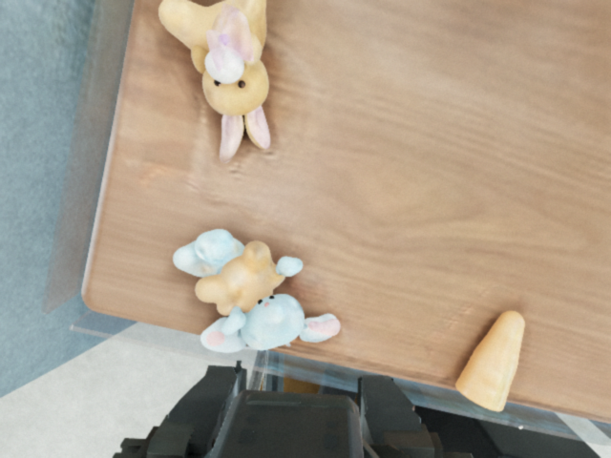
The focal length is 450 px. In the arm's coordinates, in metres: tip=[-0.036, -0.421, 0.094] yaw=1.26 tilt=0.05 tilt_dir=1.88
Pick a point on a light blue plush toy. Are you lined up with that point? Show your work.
Light blue plush toy: at (268, 319)
Where the gripper would land: (295, 304)
Gap right in the picture ~ -0.015 m
Gap up in the picture ~ 0.000 m
Picture right, in the arm's axes = (cos(yaw), sin(yaw)) = (cos(1.26), sin(1.26)) = (0.306, 0.952)
Picture up, in the arm's axes = (-sin(yaw), cos(yaw)) = (-0.952, 0.306)
Move = gap right * picture right + gap up * picture up = -0.015 * (0.306, 0.952) + 0.000 * (-0.952, 0.306) = (-0.005, -0.014) m
New position = tip + move = (-0.036, -0.421) + (-0.005, -0.014) = (-0.041, -0.435) m
Distance to move = sqrt((-0.005)**2 + (-0.014)**2) = 0.015 m
Lined up (within 0.02 m)? 0.015 < 0.02, so yes
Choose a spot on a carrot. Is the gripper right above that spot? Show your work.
Carrot: at (501, 364)
Where the gripper would land: (295, 304)
Gap right in the picture ~ 0.123 m
Gap up in the picture ~ -0.037 m
Picture right, in the arm's axes = (cos(yaw), sin(yaw)) = (cos(1.26), sin(1.26)) = (0.306, 0.952)
Picture up, in the arm's axes = (-sin(yaw), cos(yaw)) = (-0.952, 0.306)
Move = gap right * picture right + gap up * picture up = 0.123 * (0.306, 0.952) + (-0.037) * (-0.952, 0.306) = (0.073, 0.106) m
New position = tip + move = (-0.036, -0.421) + (0.073, 0.106) = (0.037, -0.315) m
Distance to move = sqrt(0.073**2 + 0.106**2) = 0.129 m
Lined up (within 0.02 m)? 0.129 >= 0.02, so no
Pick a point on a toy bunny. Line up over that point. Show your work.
Toy bunny: at (228, 27)
Where the gripper would land: (295, 304)
Gap right in the picture ~ -0.032 m
Gap up in the picture ~ 0.149 m
Picture right, in the arm's axes = (cos(yaw), sin(yaw)) = (cos(1.26), sin(1.26)) = (0.306, 0.952)
Picture up, in the arm's axes = (-sin(yaw), cos(yaw)) = (-0.952, 0.306)
Move = gap right * picture right + gap up * picture up = -0.032 * (0.306, 0.952) + 0.149 * (-0.952, 0.306) = (-0.152, 0.015) m
New position = tip + move = (-0.036, -0.421) + (-0.152, 0.015) = (-0.188, -0.406) m
Distance to move = sqrt((-0.152)**2 + 0.015**2) = 0.153 m
Already lined up (within 0.02 m)? 0.153 >= 0.02, so no
